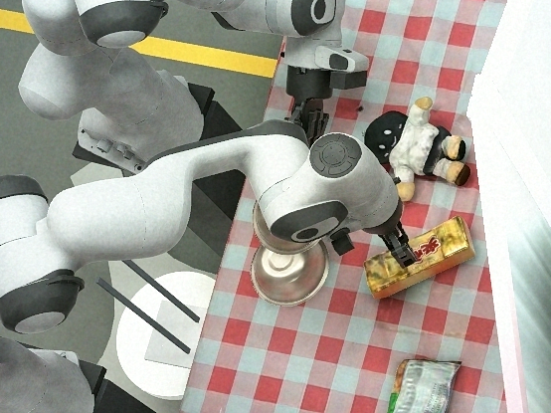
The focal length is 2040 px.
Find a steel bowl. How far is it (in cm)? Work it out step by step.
Pixel: (273, 283)
Opposite edges: (250, 277), (328, 270)
Apparent size = sqrt((328 - 250)**2 + (277 - 270)**2) = 78 px
Real size ~ 13.0 cm
Depth = focal length * real size / apparent size = 2040 * 13.0 / 78 = 340.0 cm
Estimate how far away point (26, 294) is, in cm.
265.0
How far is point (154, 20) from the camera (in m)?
2.780
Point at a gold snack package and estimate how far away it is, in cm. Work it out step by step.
Pixel: (453, 239)
Opposite edges: (367, 281), (470, 234)
Apparent size = sqrt((470 - 367)**2 + (281 - 234)**2) = 113 px
Real size ~ 17.6 cm
Depth = focal length * real size / apparent size = 2040 * 17.6 / 113 = 317.7 cm
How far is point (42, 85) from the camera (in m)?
3.048
